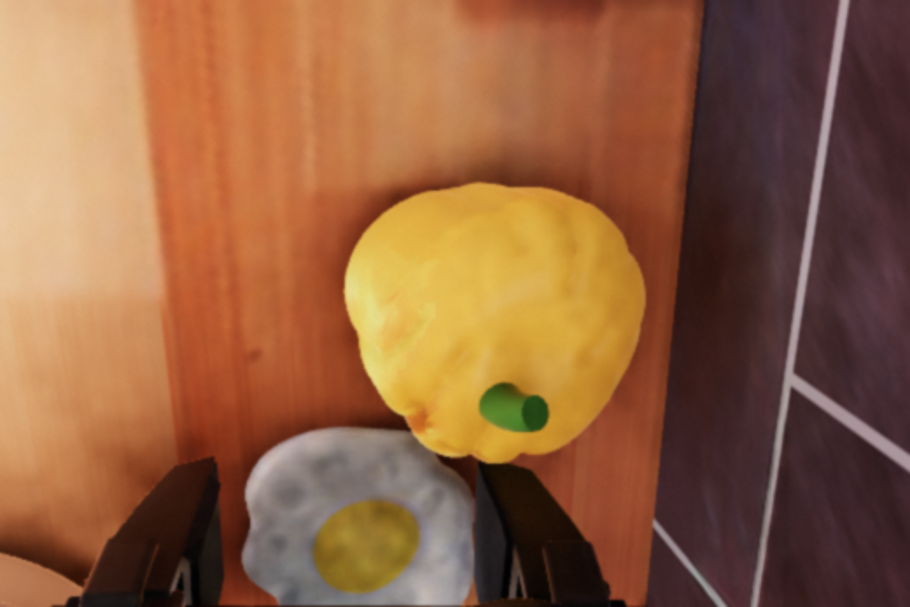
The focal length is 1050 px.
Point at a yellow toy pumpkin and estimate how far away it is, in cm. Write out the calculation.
Position in the image: (517, 301)
Edge pixels: (360, 351), (643, 286)
Size in the image = sqrt((643 - 360)^2 + (351 - 286)^2) = 290 px
True size ≈ 5.2 cm
Distance from the camera = focal length * true size / size in the image = 1050 * 5.2 / 290 = 18.8 cm
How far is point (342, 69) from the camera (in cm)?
19.6
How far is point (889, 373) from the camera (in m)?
0.157
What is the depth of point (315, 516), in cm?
22.6
